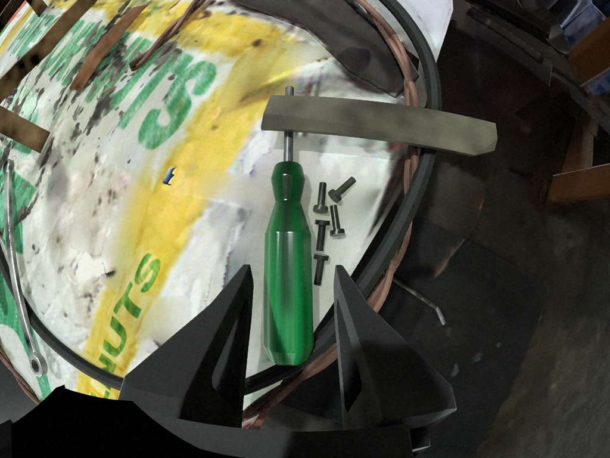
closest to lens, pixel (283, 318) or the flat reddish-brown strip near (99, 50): pixel (283, 318)
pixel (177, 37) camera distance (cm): 16.3
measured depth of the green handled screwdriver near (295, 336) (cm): 12.1
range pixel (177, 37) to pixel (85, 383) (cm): 26.9
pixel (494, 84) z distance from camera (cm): 27.4
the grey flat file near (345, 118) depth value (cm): 13.2
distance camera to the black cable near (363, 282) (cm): 13.8
